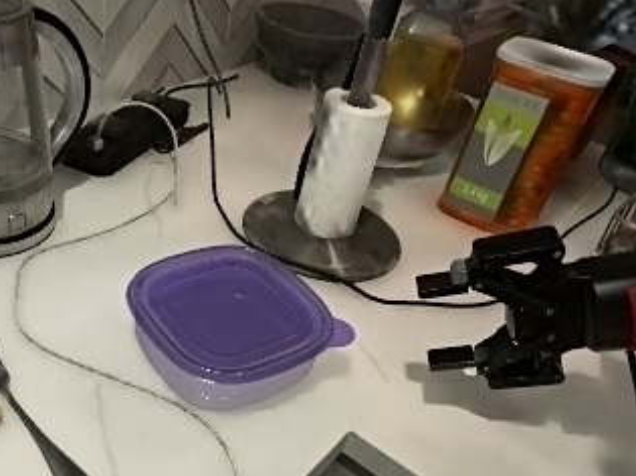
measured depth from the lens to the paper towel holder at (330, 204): 0.748 meters
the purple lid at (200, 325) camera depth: 0.542 meters
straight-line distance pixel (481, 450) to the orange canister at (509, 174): 0.411 meters
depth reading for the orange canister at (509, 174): 0.869 meters
